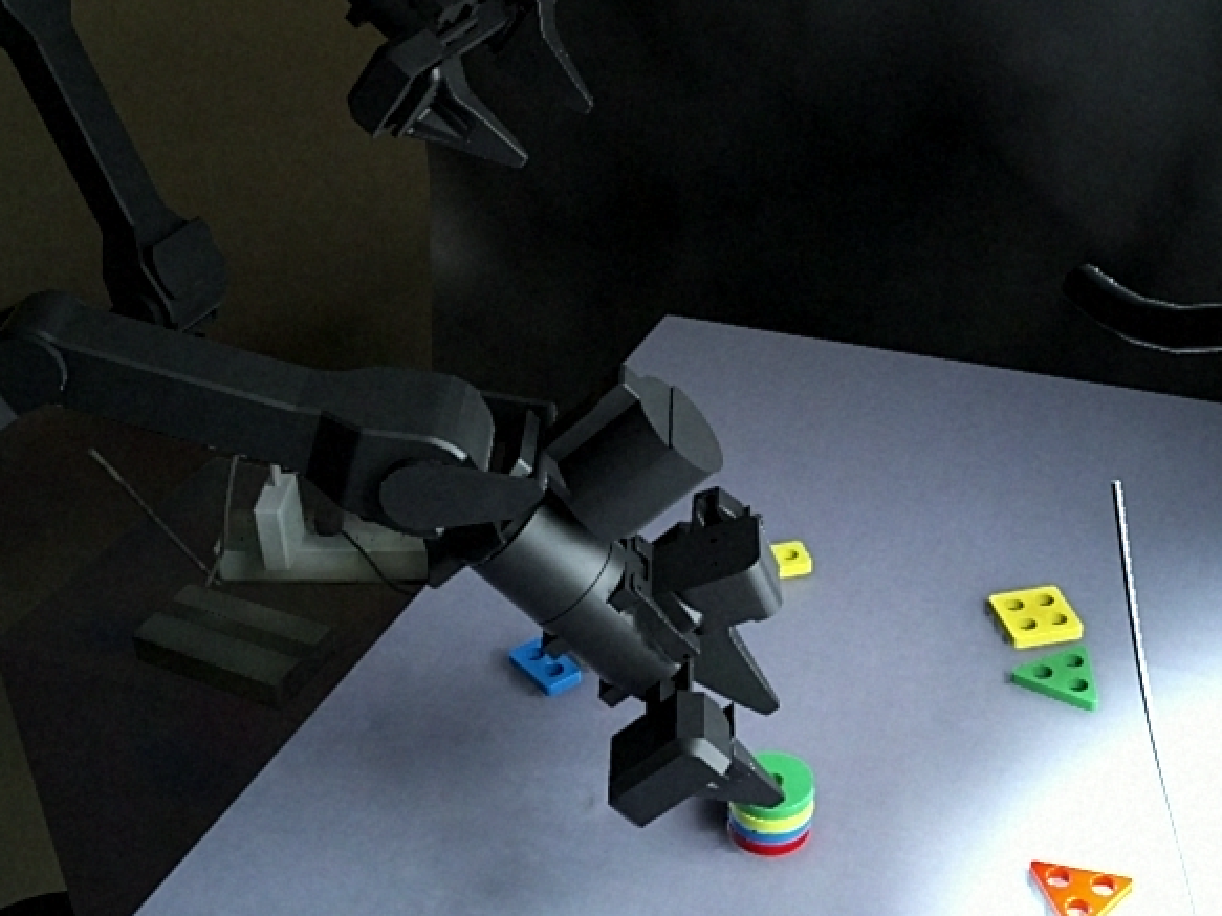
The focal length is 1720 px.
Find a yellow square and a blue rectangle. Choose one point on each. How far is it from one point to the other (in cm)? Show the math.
Yellow square: pixel (1044, 617), depth ≈ 105.8 cm
Blue rectangle: pixel (539, 671), depth ≈ 103.9 cm
Difference across the image ≈ 31.2 cm
Depth difference = 105.8 − 103.9 = 1.9 cm
Straight-line distance = √(difference across the image² + depth difference²) = √(31.2² + 1.9²) = 31.3 cm
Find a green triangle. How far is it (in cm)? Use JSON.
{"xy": [1076, 655], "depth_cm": 102.5}
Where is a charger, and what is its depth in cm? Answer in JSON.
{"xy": [271, 518], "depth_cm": 130.4}
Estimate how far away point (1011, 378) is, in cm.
132.6
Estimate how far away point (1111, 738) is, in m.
0.974
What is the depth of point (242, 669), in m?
1.237
